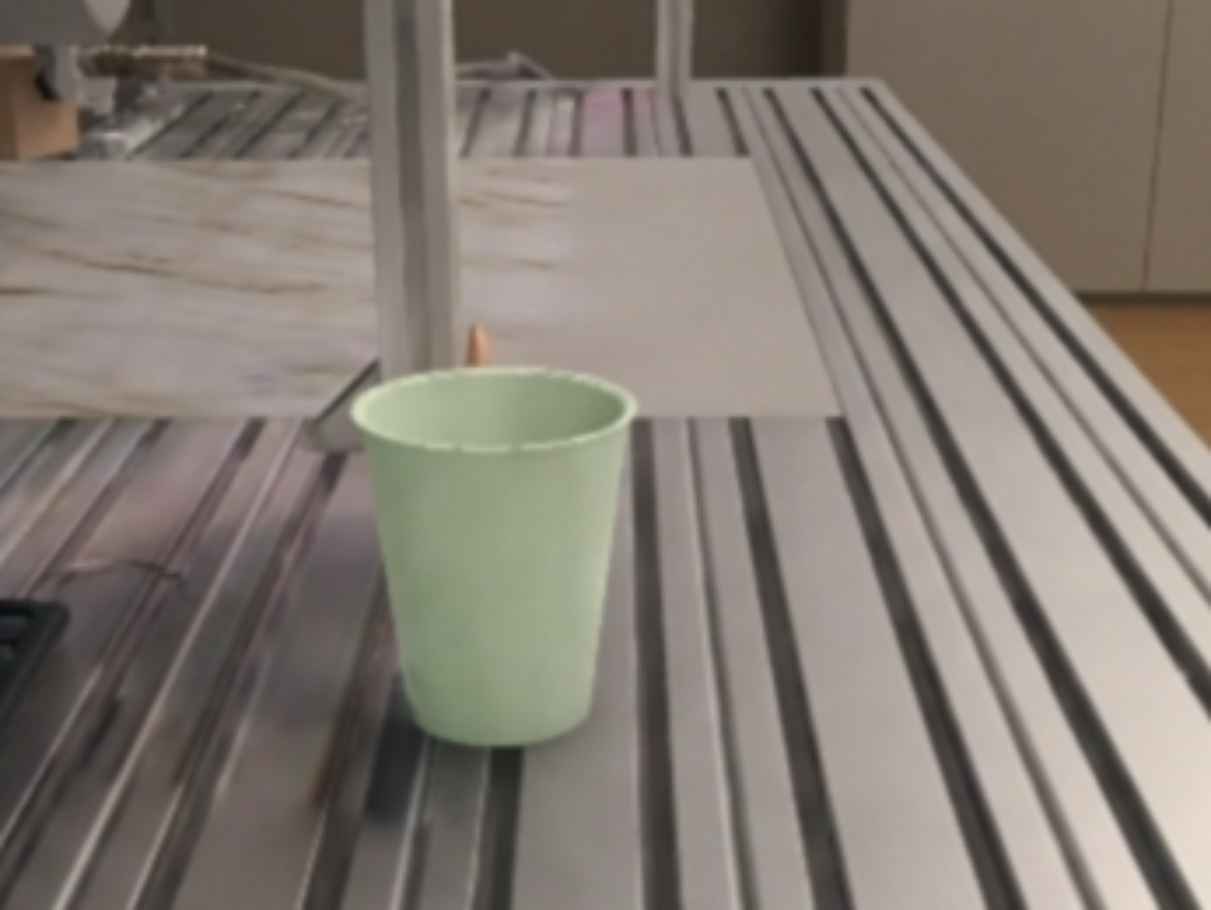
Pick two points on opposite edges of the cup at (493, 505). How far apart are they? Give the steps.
True size ≈ 11.0 cm
Edge pixels: (493, 367), (493, 744)
Size in the image = 744 − 367 = 377 px
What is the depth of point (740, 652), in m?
0.606
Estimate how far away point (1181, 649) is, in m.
0.629
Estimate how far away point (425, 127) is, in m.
0.750
